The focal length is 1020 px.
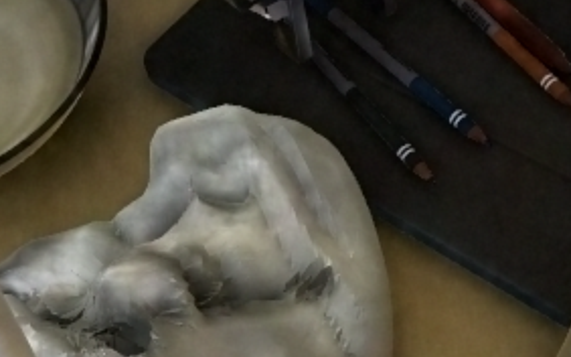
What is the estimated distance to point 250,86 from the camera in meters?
0.51

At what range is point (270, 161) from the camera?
43.0 cm

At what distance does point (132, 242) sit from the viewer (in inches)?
17.16

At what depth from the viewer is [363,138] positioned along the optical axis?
1.620 ft

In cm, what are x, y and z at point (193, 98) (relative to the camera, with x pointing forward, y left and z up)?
(51.1, 4.6, 4.0)

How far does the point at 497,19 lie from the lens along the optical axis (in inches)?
20.88

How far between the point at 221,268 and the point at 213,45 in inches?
6.67

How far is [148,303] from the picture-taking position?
0.36 m

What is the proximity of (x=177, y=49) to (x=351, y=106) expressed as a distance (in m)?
0.10

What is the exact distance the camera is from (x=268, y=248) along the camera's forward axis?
0.41 metres

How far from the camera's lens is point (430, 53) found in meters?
0.52

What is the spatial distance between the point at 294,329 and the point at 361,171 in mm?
111

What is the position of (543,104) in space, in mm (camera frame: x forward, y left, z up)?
(503, -122, 36)

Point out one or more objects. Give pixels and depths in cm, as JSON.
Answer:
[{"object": "red pen", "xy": [531, 39], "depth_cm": 51.5}, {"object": "blue pencil", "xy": [399, 67], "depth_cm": 50.9}, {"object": "orange pencil", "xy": [476, 15], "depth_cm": 52.8}, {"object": "black pencil", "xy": [420, 165], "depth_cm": 47.7}]
